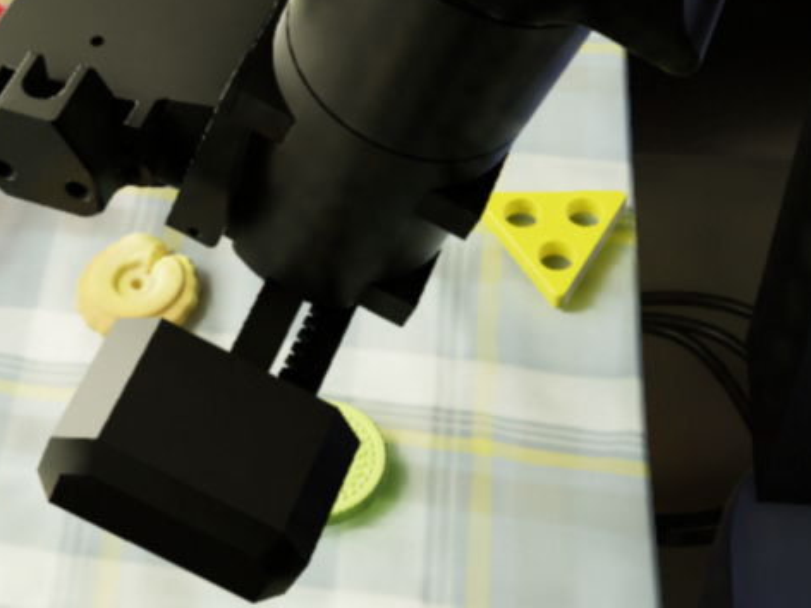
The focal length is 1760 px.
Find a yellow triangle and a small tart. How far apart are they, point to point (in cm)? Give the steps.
Yellow triangle: pixel (538, 246), depth ≈ 60.2 cm
Small tart: pixel (148, 285), depth ≈ 59.5 cm
Difference in the image plane ≈ 13.3 cm
Depth difference = 60.2 − 59.5 = 0.7 cm
Straight-line distance = √(difference in the image plane² + depth difference²) = √(13.3² + 0.7²) = 13.3 cm
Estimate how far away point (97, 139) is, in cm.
37.5
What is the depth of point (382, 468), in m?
0.550
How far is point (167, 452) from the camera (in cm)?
37.1
